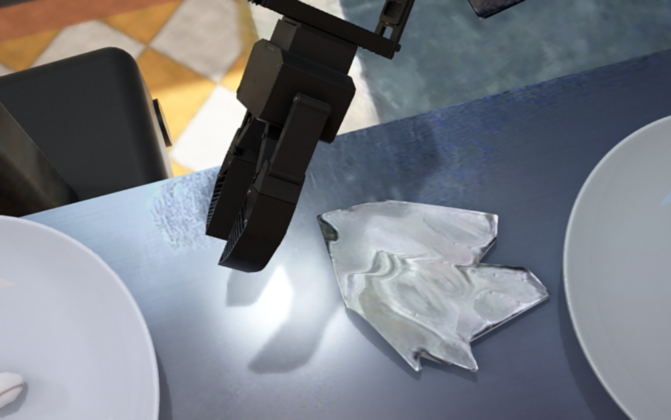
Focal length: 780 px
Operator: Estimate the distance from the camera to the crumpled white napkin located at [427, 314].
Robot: 63.9cm.
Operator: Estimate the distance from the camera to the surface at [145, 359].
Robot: 59.4cm.
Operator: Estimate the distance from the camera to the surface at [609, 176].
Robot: 65.4cm.
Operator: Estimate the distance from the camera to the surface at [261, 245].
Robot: 50.6cm.
